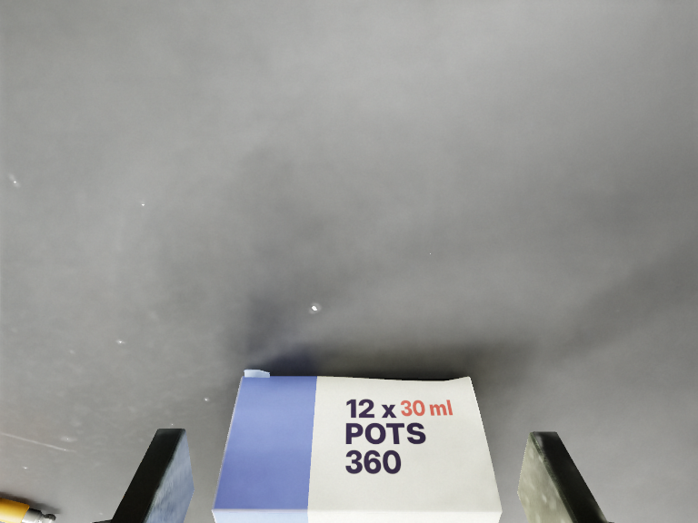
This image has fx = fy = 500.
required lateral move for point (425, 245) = right
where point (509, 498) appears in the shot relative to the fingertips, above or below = below
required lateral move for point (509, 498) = right
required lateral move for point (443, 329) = right
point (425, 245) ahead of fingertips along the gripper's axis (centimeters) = 0.6
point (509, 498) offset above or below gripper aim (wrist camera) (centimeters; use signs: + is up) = -6.8
